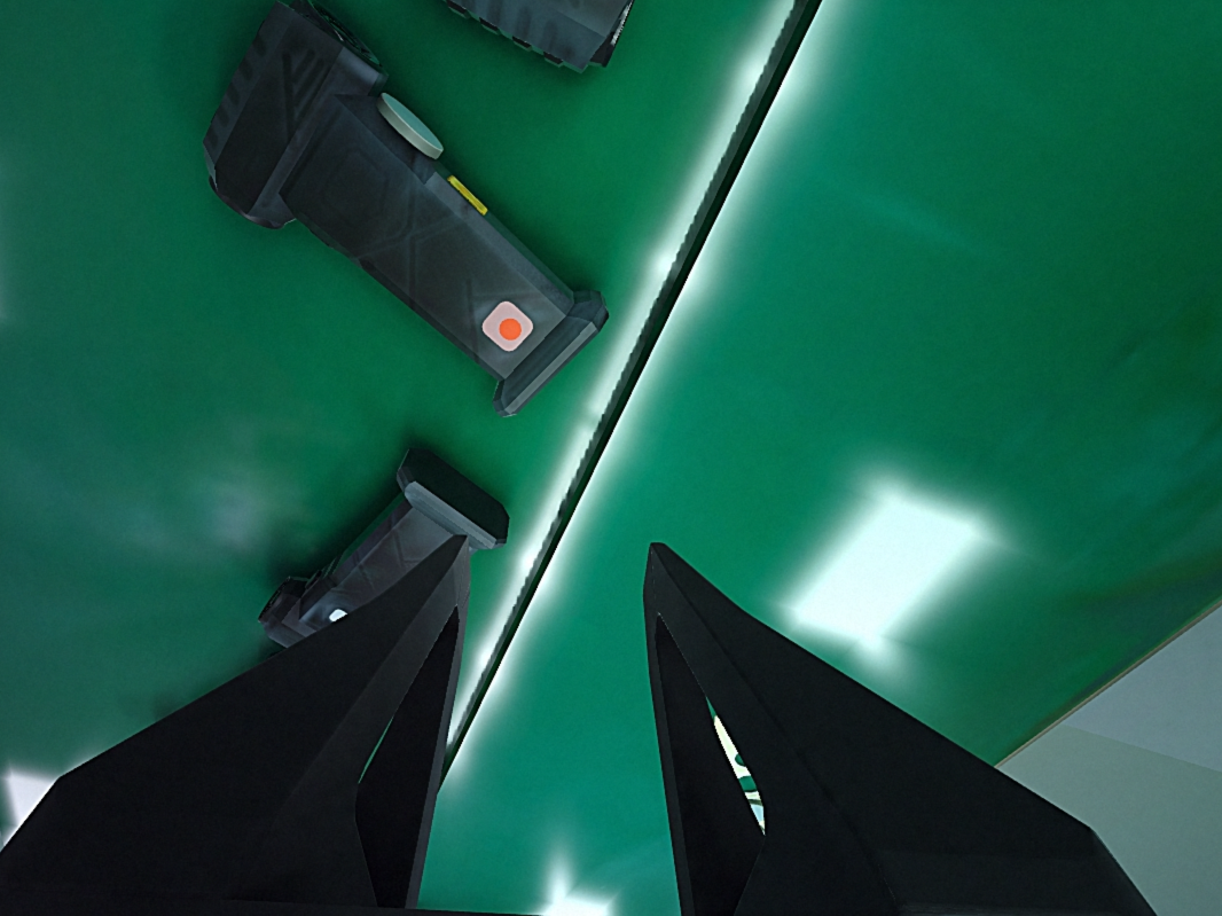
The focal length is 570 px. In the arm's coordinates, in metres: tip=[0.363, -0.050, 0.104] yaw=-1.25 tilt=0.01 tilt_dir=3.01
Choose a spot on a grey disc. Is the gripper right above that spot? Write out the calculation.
Grey disc: at (424, 142)
Going straight down, the gripper lands at: (562, 347)
Error right in the image ≈ -0.051 m
Error up in the image ≈ 0.072 m
Image right, in the arm's axes = (cos(yaw), sin(yaw)) = (cos(-1.25), sin(-1.25)) = (0.315, -0.949)
Image up, in the arm's axes = (-sin(yaw), cos(yaw)) = (0.949, 0.315)
Move = error right × image right + error up × image up = -0.051 × (0.315, -0.949) + 0.072 × (0.949, 0.315) = (0.052, 0.071) m
Target = tip + move = (0.363, -0.050) + (0.052, 0.071) = (0.415, 0.021) m
Length of the move = √(0.052² + 0.071²) = 0.088 m
Lined up (within 0.02 m)? 0.088 ≥ 0.02, so no
